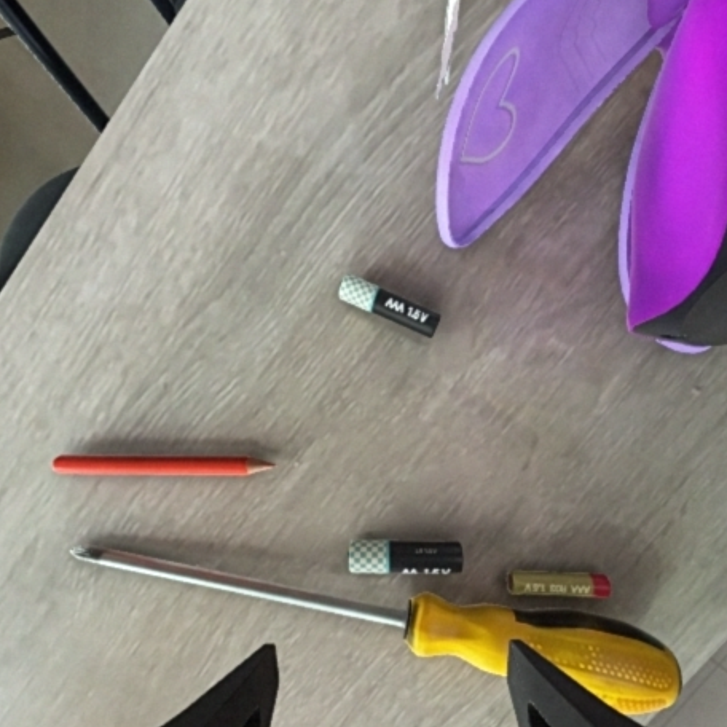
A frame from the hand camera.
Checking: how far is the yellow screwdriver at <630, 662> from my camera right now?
~96 mm
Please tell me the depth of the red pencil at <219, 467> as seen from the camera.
~150 mm
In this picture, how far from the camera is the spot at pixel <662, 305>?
~108 mm
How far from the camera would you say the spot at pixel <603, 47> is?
~154 mm
